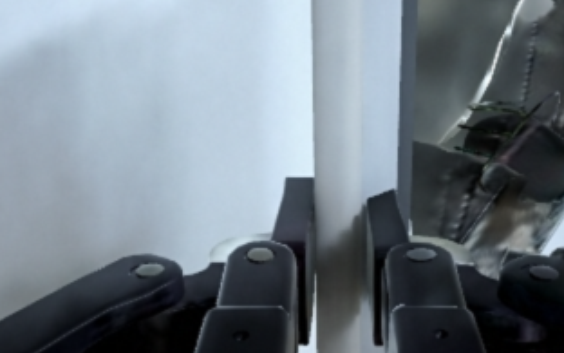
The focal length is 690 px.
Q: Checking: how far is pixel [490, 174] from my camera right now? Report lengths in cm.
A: Roughly 67.3 cm.
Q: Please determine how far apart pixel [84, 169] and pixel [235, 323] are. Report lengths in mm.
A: Looks like 177 mm.
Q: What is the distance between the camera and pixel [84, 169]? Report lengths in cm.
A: Depth: 25.8 cm.
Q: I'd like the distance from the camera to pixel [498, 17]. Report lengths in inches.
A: The depth is 40.3 in.
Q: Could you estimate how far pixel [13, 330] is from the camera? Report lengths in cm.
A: Maybe 10.2 cm.
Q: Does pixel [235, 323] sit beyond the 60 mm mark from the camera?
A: yes
